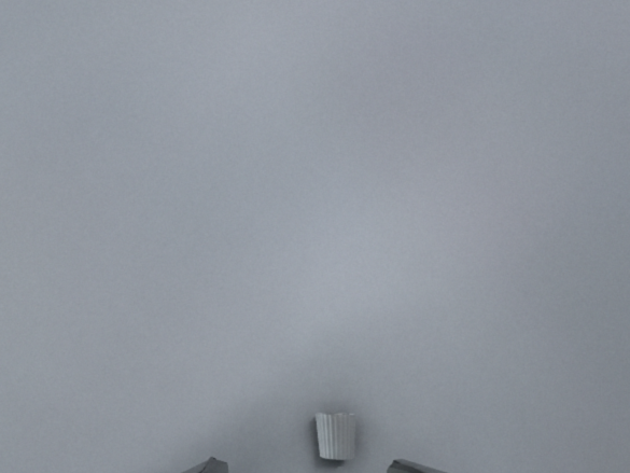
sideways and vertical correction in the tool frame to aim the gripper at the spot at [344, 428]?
The sideways and vertical offset from the gripper's axis to the spot at [344, 428] is 1.9 cm right and 3.3 cm down.

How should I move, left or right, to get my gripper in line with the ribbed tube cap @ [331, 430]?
Confirmed: right.

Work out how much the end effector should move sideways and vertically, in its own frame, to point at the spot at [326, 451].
It's 1.2 cm right and 4.1 cm down in the gripper's frame.

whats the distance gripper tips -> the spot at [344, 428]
Around 5.8 cm, I'd say.

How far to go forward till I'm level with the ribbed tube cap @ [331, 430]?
4.3 cm ahead.

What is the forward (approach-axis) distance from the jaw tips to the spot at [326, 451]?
4.0 cm along the approach axis.

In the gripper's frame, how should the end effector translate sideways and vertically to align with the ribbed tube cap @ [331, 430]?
Go 1.3 cm right and 3.4 cm down.

